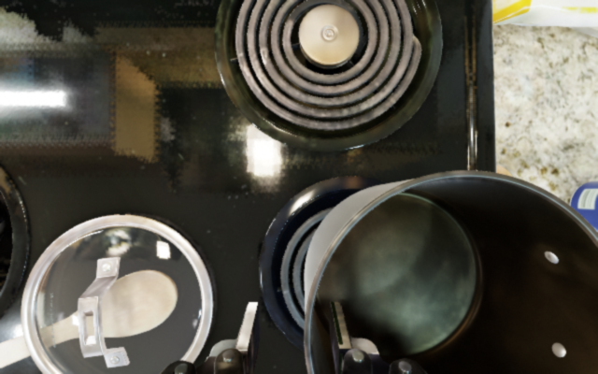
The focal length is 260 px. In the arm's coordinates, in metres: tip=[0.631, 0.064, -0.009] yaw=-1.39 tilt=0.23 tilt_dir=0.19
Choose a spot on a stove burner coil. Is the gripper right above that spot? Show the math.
Stove burner coil: at (301, 256)
Spot straight below the gripper: (296, 272)
Offset right in the image ≈ 0.004 m
Offset up in the image ≈ 0.015 m
Image right, in the arm's axes = (cos(yaw), sin(yaw)) = (cos(-1.39), sin(-1.39)) = (0.180, -0.984)
Image up, in the arm's axes = (-sin(yaw), cos(yaw)) = (0.984, 0.180)
Move = offset right · image right + offset up · image up = 0.004 · (0.180, -0.984) + 0.015 · (0.984, 0.180) = (0.015, -0.001) m
New position = tip + move = (0.631, 0.064) + (0.015, -0.001) = (0.646, 0.063) m
Distance to move = √(0.015² + (-0.001)²) = 0.015 m
Lined up (within 0.02 m)? 0.015 < 0.02, so yes
